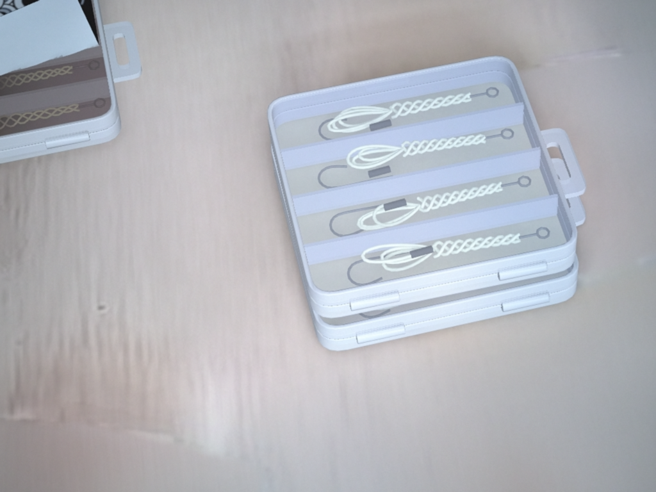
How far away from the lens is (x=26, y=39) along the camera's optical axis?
0.449 meters

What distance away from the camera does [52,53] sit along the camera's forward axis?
45.6cm

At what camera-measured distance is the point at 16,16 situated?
0.442 m

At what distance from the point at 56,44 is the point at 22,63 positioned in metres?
0.011

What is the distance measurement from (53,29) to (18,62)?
0.014 m

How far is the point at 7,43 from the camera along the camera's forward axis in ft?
1.469

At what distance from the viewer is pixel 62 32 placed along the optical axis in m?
0.452

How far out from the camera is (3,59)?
0.451 meters

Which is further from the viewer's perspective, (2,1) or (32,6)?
(2,1)

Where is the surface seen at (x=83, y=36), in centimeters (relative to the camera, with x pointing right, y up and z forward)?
(-6.7, 5.8, 45.5)

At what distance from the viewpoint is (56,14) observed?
44.6 centimetres

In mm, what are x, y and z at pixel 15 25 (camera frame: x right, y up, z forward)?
(-84, 59, 444)

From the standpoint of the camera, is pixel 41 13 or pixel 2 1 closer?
pixel 41 13

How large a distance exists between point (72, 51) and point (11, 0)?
0.099ft

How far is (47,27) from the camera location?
0.448 meters

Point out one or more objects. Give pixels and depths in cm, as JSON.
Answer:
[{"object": "hook box", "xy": [426, 230], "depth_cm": 40.1}]
